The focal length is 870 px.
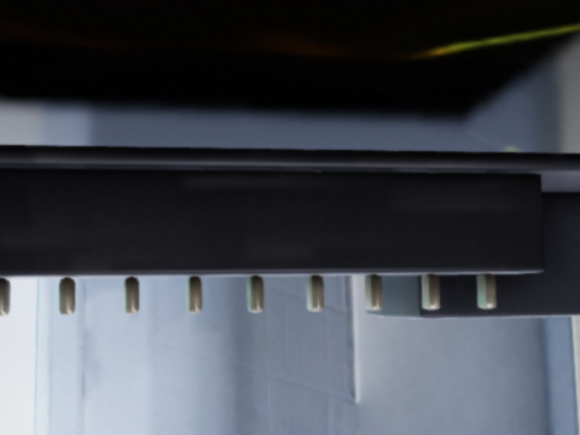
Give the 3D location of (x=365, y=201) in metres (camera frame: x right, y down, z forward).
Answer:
(0.006, -0.001, 0.071)

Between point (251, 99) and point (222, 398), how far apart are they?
48.40 inches

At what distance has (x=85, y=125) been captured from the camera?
0.09m

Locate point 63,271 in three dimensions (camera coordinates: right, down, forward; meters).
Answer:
(-0.017, 0.004, 0.066)

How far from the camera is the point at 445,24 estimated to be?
6.6 cm

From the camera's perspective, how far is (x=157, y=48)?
0.229ft

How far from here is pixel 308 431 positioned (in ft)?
4.35

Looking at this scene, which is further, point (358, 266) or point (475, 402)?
point (475, 402)

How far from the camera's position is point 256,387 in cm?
130.3

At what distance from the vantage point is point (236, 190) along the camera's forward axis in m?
0.07

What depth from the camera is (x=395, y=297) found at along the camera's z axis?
9.1cm

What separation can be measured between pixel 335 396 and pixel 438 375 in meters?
0.19

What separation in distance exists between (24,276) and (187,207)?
0.044 ft

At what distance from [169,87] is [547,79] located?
3.5 cm

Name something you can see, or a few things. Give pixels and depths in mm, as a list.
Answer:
- black electronic component (514, 226): 74 mm

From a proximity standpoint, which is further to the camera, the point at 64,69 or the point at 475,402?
the point at 475,402

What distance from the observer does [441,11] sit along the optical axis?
0.207 ft

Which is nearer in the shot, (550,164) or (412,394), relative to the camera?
(550,164)
